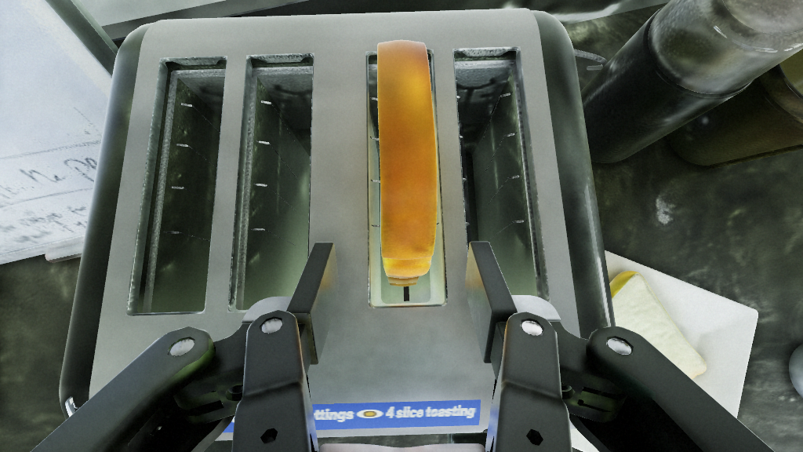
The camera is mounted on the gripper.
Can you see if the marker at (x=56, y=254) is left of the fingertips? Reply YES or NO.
YES
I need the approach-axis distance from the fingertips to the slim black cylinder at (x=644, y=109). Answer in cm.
17.6 cm
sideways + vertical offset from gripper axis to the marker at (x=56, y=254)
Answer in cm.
left by 35.4 cm, down by 11.2 cm
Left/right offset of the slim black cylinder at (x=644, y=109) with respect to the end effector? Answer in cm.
right by 20.1 cm
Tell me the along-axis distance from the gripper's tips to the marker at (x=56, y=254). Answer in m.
0.172 m
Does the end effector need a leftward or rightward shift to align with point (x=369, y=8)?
left
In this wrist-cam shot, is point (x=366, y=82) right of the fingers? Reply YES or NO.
NO
